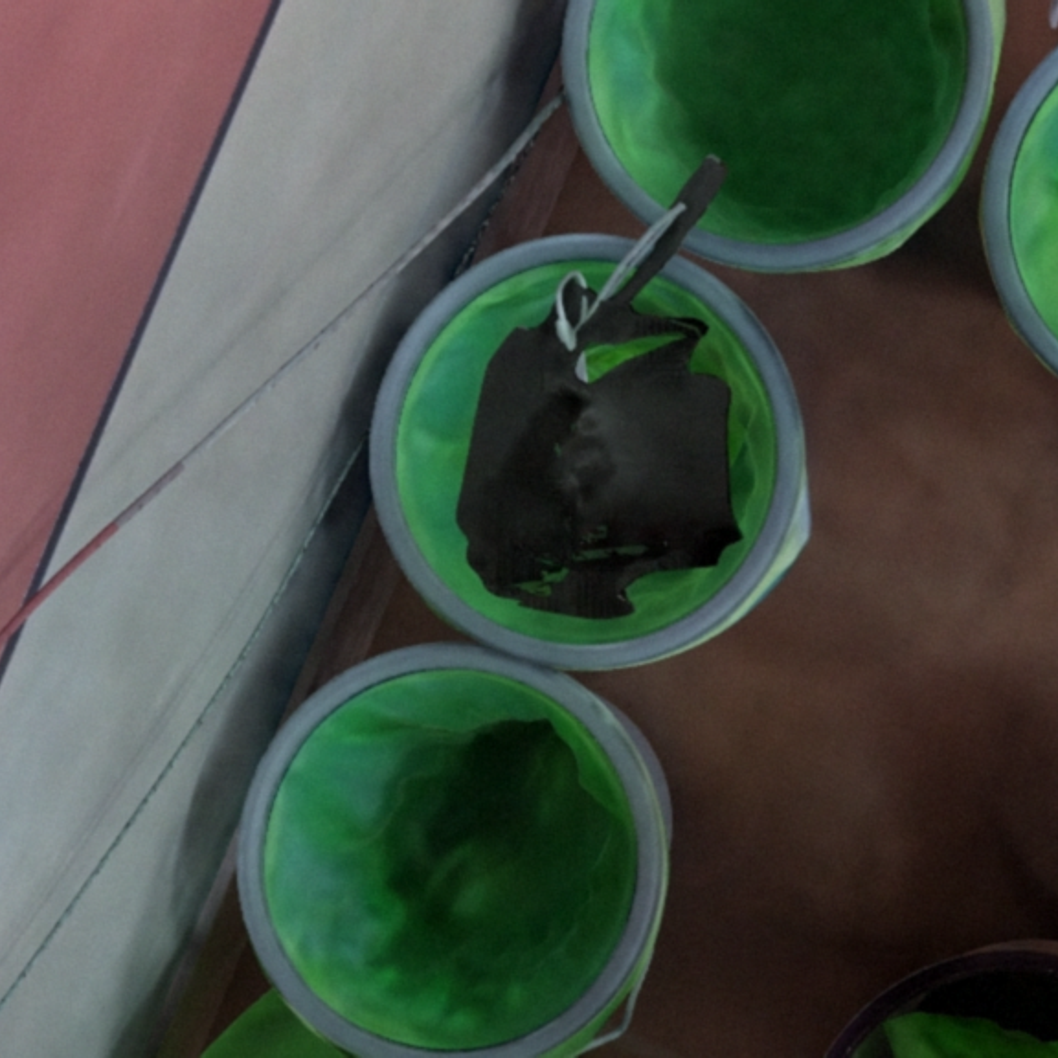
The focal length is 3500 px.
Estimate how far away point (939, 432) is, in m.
2.398
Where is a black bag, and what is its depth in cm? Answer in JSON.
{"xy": [555, 458], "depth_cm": 210.4}
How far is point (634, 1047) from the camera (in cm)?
241.3
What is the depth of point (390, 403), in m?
2.136
